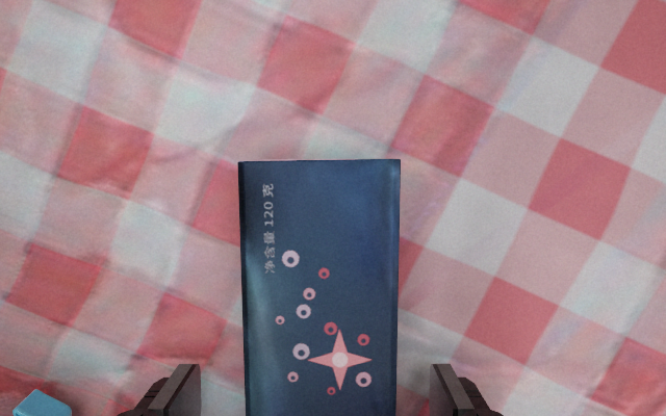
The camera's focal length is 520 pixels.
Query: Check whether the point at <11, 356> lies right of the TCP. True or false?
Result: false
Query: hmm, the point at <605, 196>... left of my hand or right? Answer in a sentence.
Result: To center on the point at <605, 196>, the arm must translate right.
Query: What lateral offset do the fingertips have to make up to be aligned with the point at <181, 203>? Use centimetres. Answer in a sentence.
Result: The TCP must translate sideways to align with the point at <181, 203>, by 5 centimetres to the left.
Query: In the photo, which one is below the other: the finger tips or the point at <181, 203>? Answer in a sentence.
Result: The finger tips appear below the point at <181, 203> in the photo.
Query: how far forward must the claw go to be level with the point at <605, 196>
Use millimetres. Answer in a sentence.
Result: The forward distance from the fingertips along the gripper's pointing direction to the point at <605, 196> is 15 millimetres.
